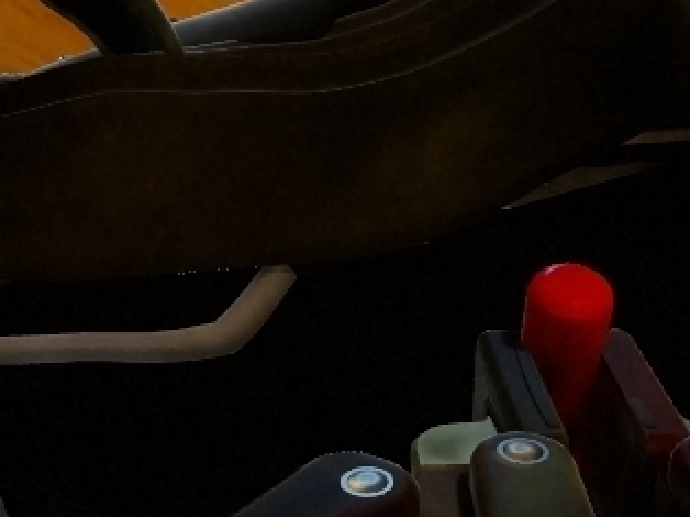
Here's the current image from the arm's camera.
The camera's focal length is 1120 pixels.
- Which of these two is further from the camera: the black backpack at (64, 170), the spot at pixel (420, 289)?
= spot at pixel (420, 289)
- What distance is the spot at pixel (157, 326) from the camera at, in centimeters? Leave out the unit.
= 57.8
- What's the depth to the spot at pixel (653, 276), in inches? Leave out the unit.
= 18.4
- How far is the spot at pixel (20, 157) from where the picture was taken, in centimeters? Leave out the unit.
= 14.7
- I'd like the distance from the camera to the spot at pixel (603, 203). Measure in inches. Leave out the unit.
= 19.5
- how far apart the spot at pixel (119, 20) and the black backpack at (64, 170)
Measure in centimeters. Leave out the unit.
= 2.6
